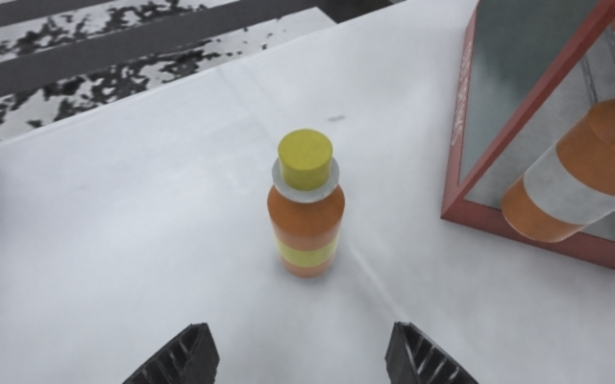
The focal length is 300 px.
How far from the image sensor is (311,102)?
300 mm

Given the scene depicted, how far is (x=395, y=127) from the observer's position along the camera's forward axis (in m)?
0.280

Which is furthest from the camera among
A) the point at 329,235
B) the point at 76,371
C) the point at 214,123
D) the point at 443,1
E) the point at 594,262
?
the point at 443,1

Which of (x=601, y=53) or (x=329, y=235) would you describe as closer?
(x=329, y=235)

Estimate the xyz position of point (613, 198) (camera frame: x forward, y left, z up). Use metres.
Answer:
(0.130, -0.135, -0.003)

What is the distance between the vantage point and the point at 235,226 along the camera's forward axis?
0.737ft

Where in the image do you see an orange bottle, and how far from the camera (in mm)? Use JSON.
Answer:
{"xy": [314, 204], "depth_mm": 137}

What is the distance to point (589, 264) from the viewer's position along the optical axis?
0.207 m

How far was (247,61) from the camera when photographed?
13.28 inches

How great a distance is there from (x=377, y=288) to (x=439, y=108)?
0.643ft

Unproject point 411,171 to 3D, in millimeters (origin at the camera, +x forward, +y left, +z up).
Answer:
(252, -89, 18)

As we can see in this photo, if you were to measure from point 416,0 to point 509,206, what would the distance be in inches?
14.44

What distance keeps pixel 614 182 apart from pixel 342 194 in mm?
115

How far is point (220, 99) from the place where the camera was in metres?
0.303

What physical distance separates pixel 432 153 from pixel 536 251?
4.19 inches

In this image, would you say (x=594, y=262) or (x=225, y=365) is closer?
(x=225, y=365)

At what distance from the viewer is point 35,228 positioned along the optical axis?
224mm

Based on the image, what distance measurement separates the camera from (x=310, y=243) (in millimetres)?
150
